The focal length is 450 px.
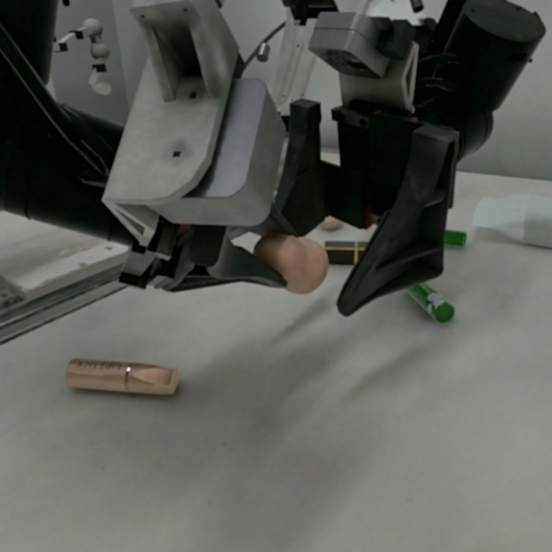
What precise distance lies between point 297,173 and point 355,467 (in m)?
0.20

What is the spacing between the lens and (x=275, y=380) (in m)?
0.34

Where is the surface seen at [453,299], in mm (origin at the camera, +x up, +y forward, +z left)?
(-22, 440, -174)

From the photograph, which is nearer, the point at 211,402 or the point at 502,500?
the point at 502,500

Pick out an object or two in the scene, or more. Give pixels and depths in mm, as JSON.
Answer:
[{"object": "beige makeup sponge", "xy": [297, 265], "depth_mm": 286}, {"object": "brown copper lipstick tube", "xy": [145, 382], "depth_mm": 325}]

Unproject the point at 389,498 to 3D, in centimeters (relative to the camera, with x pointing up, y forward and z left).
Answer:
(-12.0, 25.3, -6.1)

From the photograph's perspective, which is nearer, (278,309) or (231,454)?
(231,454)

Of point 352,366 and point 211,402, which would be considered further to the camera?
point 352,366

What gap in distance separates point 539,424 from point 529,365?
0.06 metres

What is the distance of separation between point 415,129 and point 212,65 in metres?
0.18

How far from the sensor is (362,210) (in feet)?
1.13

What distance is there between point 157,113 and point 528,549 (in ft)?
0.84

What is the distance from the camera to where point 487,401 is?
1.035ft

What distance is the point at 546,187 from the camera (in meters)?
0.77

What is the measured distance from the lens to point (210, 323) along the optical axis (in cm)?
42.0

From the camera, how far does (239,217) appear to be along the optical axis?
0.14 metres

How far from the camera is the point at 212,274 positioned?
8.13 inches

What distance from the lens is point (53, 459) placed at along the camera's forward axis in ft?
0.94
